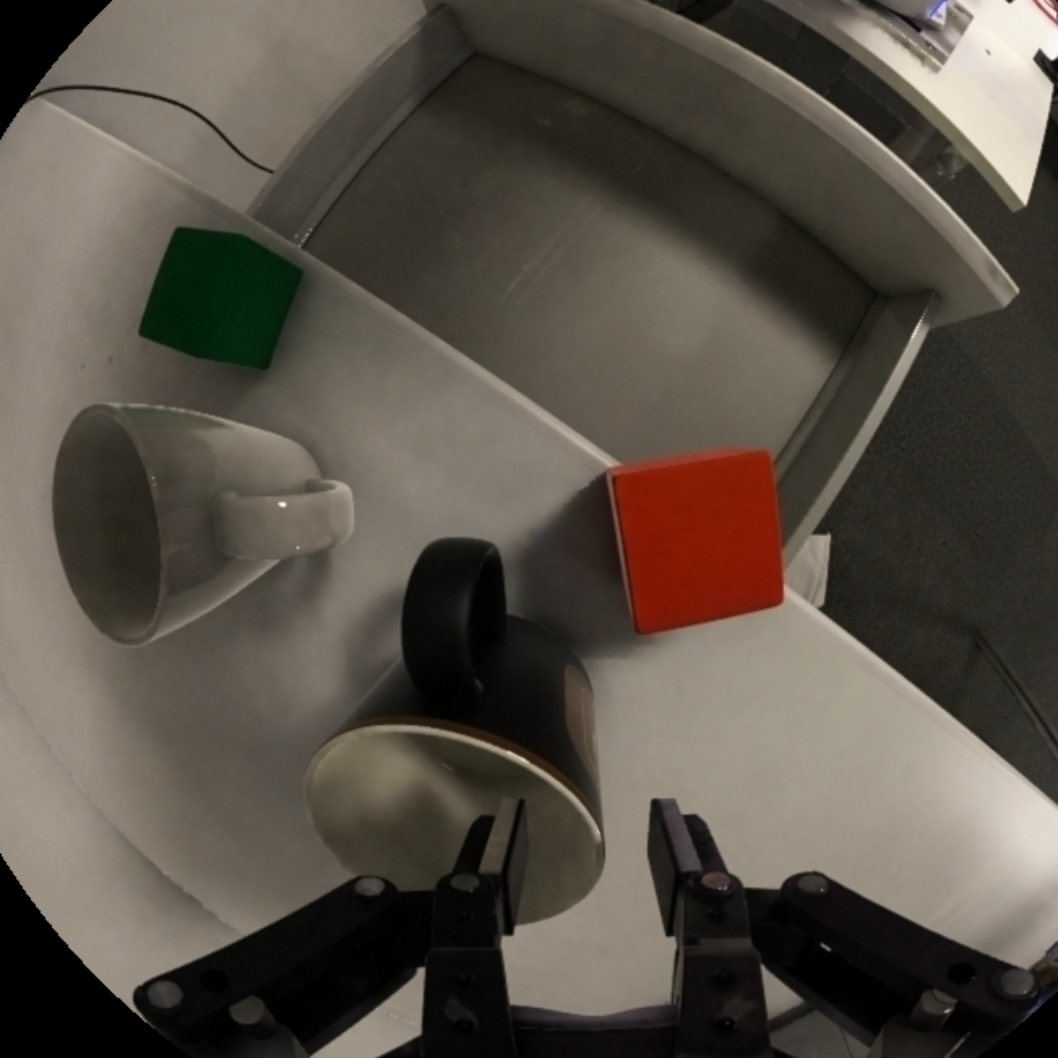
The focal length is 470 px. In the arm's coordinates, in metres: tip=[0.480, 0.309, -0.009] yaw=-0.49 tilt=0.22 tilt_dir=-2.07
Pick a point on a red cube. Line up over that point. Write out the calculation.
Red cube: pixel (721, 541)
Where the gripper would land: (587, 758)
Error right in the image ~ 0.040 m
Error up in the image ~ 0.078 m
Image right, in the arm's axes = (cos(yaw), sin(yaw)) = (cos(-0.49), sin(-0.49)) = (0.882, -0.471)
Image up, in the arm's axes = (-sin(yaw), cos(yaw)) = (0.471, 0.882)
Move = error right * image right + error up * image up = 0.040 * (0.882, -0.471) + 0.078 * (0.471, 0.882) = (0.072, 0.050) m
Goal = tip + move = (0.480, 0.309) + (0.072, 0.050) = (0.552, 0.359) m
Distance to move = sqrt(0.072**2 + 0.050**2) = 0.088 m
Already lined up (within 0.02 m)? 0.088 >= 0.02, so no
